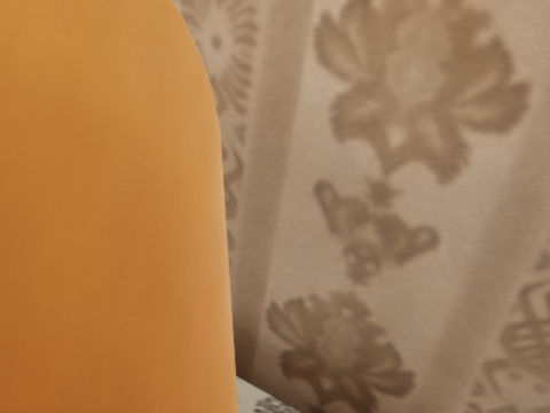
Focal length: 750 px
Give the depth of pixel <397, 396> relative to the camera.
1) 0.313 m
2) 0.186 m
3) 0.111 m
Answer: 1)
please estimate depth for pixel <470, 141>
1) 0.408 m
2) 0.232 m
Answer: 2)
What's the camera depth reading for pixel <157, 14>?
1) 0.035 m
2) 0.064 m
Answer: 2)
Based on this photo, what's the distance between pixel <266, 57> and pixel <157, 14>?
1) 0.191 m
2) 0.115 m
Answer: 1)
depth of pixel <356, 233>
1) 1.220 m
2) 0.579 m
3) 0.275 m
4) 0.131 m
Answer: 3)
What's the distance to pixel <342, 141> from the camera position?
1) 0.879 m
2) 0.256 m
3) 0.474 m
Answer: 2)
